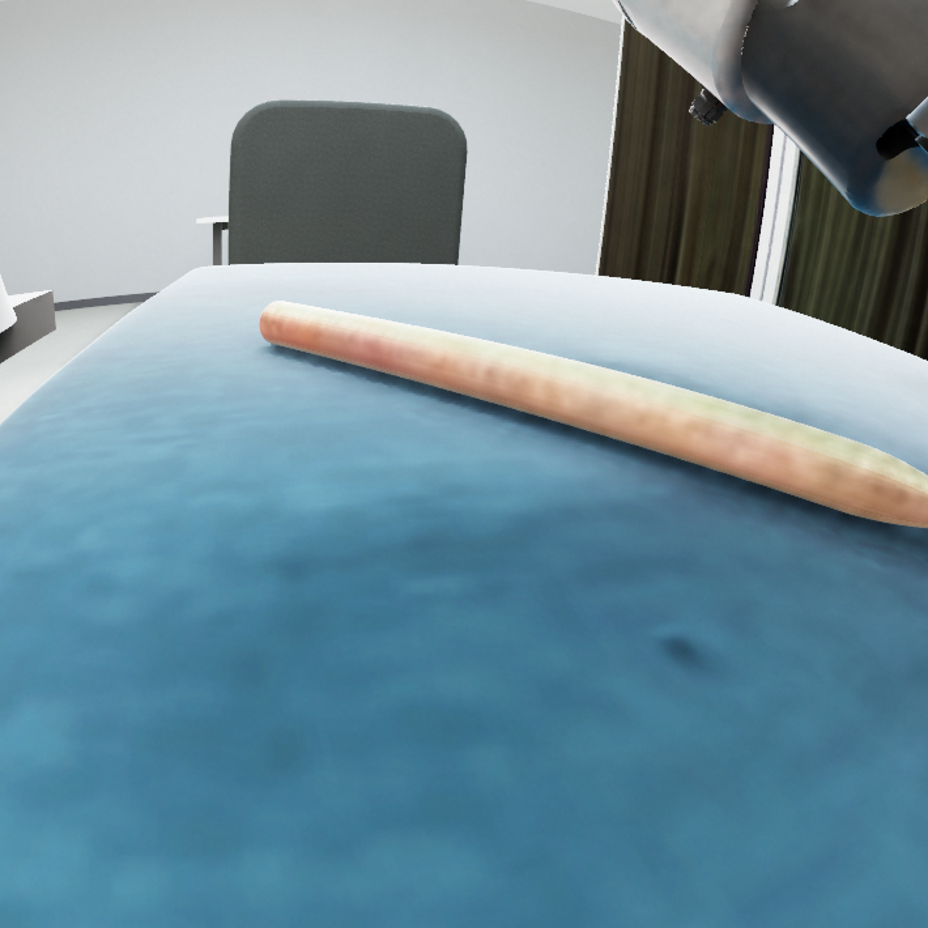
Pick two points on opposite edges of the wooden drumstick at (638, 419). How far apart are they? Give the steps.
Real size ≈ 1.6 cm
Edges: (631, 444), (650, 380)
Apparent size = sqrt((650 - 631)^2 + (444 - 380)^2) = 67 px
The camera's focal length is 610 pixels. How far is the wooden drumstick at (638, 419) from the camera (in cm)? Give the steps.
Distance = focal length * real size / apparent size = 610 * 1.6 / 67 = 14.6 cm
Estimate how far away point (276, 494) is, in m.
0.110
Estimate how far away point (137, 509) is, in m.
0.100
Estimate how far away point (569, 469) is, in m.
0.131
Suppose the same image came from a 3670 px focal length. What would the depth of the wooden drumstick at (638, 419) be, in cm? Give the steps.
Distance = focal length * real size / apparent size = 3670 * 1.6 / 67 = 87.6 cm
